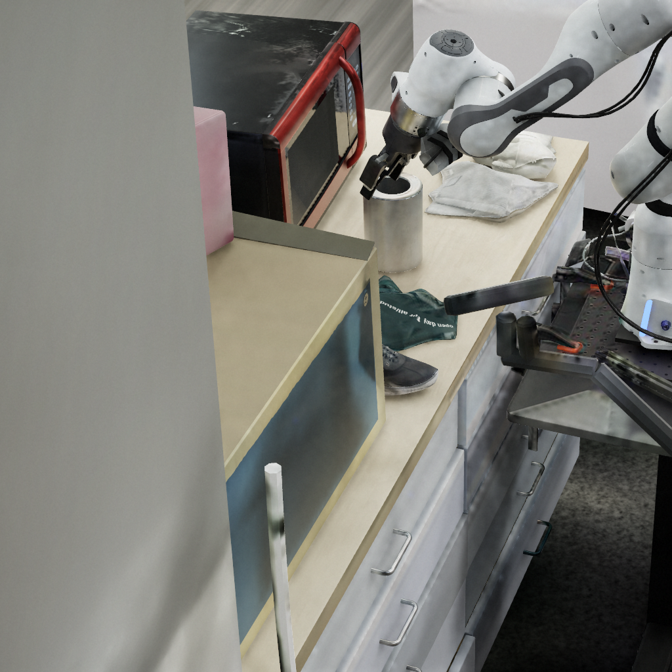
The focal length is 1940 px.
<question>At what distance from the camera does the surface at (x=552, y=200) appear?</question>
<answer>368 cm</answer>
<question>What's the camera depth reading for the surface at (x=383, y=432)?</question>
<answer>308 cm</answer>
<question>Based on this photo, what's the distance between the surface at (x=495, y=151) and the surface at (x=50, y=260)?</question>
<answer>141 cm</answer>
